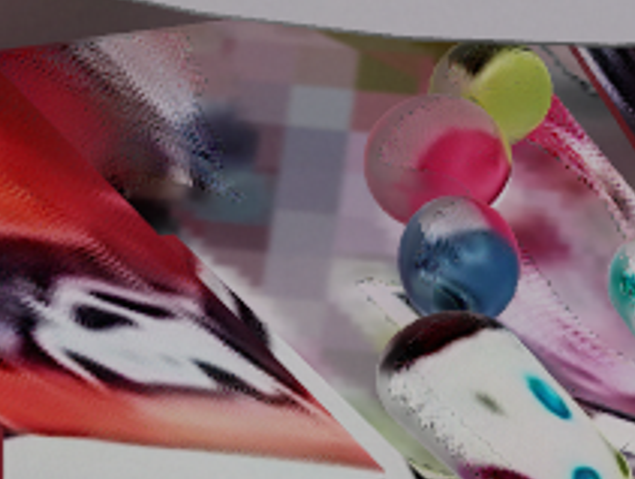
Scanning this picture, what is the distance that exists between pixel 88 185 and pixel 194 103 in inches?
5.67

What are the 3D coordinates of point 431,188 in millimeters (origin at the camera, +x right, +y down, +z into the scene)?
(43, -19, 1890)

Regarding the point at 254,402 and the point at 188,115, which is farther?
the point at 188,115

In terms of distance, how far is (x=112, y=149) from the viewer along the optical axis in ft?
6.408

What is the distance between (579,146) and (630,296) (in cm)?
11.9

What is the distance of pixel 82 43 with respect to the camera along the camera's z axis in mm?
2000

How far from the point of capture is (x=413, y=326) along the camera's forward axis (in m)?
1.820

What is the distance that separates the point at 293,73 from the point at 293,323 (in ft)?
0.478

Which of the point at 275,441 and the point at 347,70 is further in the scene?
the point at 347,70

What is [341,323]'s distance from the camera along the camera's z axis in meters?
1.884

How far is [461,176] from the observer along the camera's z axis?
189.0 cm

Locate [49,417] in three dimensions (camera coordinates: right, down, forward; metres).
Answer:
(-0.093, 0.062, 1.748)

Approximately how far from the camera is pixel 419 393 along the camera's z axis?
5.927 ft

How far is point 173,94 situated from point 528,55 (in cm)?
14.4

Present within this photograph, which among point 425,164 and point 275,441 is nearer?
point 275,441

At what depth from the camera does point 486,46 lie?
1940 mm

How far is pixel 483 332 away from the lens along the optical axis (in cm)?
181.4
